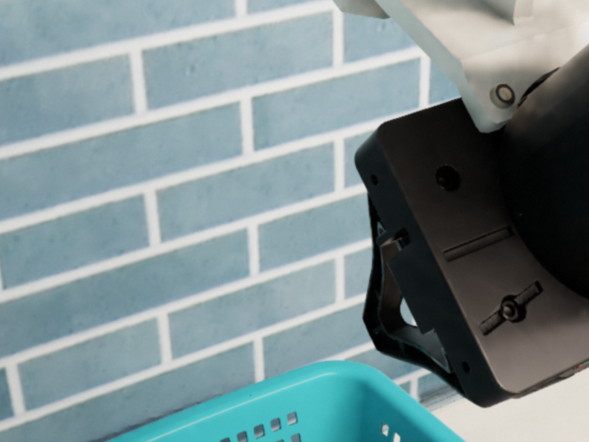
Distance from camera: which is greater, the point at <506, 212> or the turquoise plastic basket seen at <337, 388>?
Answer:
turquoise plastic basket seen at <337, 388>
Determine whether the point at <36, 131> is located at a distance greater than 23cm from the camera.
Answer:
Yes
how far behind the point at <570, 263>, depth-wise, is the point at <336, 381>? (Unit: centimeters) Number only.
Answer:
39
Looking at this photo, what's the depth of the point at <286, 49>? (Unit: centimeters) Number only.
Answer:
62
